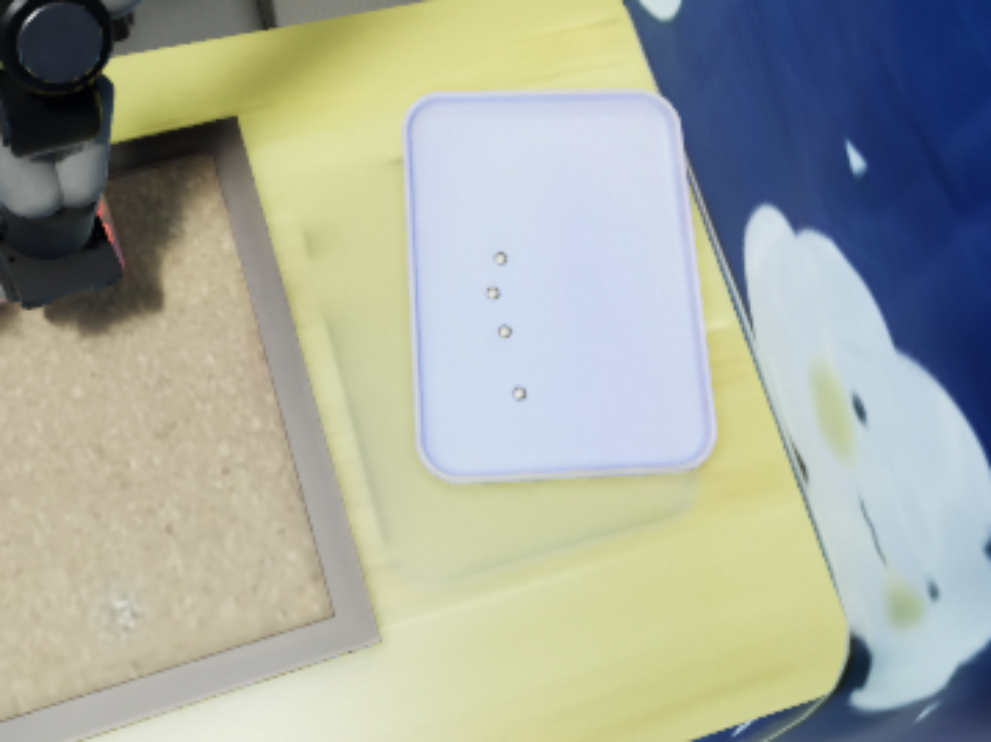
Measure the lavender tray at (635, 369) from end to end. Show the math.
True span: about 30.8 cm
Endpoints: (548, 91), (568, 478)
Span in the image = sqrt((568 - 548)^2 + (478 - 91)^2) = 388 px
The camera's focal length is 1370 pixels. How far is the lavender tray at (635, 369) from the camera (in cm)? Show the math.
Distance from the camera = focal length * true span / span in the image = 1370 * 30.8 / 388 = 108.8 cm
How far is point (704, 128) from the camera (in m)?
1.05
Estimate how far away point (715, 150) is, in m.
1.03
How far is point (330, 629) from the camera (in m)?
0.92
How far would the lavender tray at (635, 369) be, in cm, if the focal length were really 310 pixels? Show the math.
Distance from the camera = focal length * true span / span in the image = 310 * 30.8 / 388 = 24.6 cm
